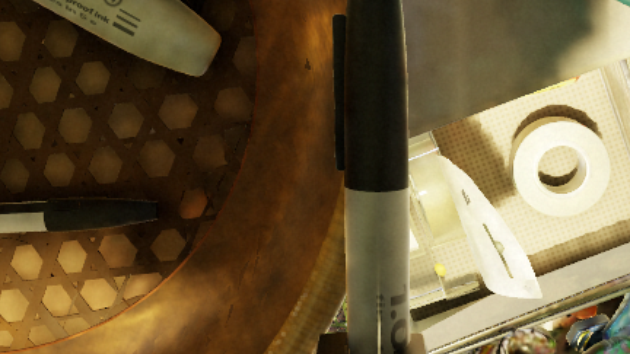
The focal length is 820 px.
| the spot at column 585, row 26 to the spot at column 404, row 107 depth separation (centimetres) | 8 |
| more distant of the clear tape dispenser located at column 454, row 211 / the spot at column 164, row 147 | clear tape dispenser located at column 454, row 211 |
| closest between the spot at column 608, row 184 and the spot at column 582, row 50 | spot at column 582, row 50 |
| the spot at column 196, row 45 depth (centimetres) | 22 |
